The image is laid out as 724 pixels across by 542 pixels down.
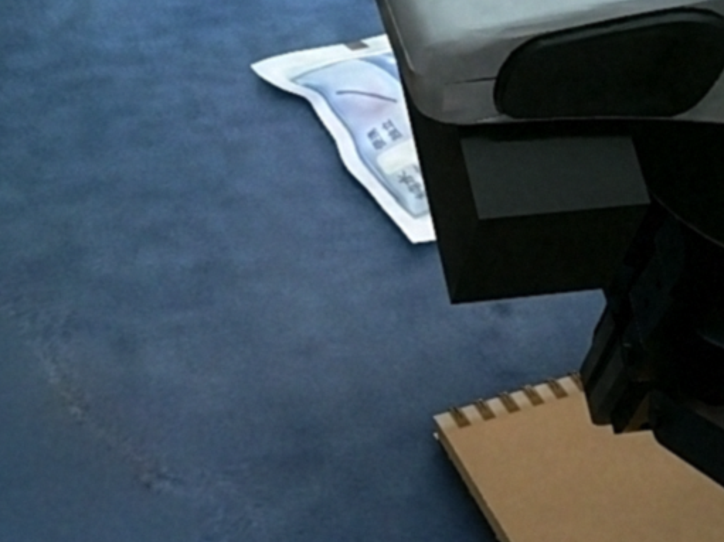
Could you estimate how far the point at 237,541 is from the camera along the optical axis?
1.584 ft

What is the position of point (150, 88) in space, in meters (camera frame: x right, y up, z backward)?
(-0.085, 0.074, -0.676)

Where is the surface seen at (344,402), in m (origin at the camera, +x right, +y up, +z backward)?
(-0.005, -0.041, -0.529)

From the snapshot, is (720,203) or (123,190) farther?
(123,190)

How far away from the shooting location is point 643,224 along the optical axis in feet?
1.143

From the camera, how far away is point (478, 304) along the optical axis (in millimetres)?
567

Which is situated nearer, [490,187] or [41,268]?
[490,187]

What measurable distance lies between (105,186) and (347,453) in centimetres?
16.8

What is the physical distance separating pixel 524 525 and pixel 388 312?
11.4 centimetres

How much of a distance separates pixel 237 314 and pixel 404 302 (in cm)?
5.7

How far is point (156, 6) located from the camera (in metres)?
0.729

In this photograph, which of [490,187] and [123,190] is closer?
[490,187]

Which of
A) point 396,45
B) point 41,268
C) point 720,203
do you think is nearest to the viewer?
point 396,45

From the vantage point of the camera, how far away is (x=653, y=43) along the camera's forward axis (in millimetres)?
222

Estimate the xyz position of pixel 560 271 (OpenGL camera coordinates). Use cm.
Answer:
(2.9, 0.0, -24.8)

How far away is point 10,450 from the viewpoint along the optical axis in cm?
51.2

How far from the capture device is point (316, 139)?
647 mm

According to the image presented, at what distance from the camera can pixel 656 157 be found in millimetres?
282

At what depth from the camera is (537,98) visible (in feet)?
0.750

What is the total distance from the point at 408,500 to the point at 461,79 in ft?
0.943

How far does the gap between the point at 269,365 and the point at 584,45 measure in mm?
334

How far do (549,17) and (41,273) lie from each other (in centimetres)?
39.1

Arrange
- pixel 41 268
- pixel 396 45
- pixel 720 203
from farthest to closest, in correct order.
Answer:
1. pixel 41 268
2. pixel 720 203
3. pixel 396 45
